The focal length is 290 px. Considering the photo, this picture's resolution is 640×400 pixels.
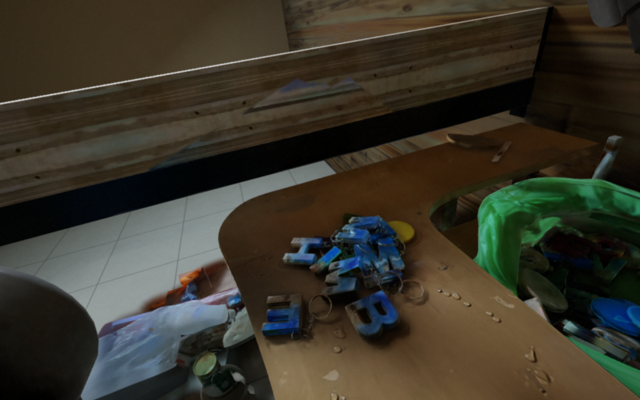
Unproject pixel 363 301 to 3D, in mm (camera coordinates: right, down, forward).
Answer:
(43, 101, 289)

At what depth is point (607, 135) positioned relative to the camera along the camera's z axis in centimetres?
53.1

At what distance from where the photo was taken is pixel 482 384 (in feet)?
0.73

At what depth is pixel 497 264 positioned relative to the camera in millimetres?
316

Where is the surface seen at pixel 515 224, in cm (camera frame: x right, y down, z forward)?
(22.6, 2.9, 33.8)

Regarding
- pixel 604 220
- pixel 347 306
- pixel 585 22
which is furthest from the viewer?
pixel 585 22

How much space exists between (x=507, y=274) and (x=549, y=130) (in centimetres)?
44.4

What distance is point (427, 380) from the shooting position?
0.23 meters

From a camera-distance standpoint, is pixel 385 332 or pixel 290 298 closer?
pixel 385 332

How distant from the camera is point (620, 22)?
0.22 meters

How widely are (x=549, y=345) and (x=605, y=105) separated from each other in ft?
1.69

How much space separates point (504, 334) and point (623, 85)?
1.716 ft

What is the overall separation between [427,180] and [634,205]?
0.24 m

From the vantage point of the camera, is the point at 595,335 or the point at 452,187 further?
the point at 452,187

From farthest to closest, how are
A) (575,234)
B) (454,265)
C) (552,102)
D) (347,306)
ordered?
(552,102) > (575,234) > (454,265) > (347,306)

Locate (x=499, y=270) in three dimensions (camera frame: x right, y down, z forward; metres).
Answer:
(0.194, 0.077, 0.315)

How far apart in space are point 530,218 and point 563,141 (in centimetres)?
32.2

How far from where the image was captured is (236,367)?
2.797ft

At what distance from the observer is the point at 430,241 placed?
1.194 ft

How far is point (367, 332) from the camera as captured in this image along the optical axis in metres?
0.26

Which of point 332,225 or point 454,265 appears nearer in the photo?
point 454,265

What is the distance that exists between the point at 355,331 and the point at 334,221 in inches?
7.02

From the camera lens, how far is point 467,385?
0.733 ft
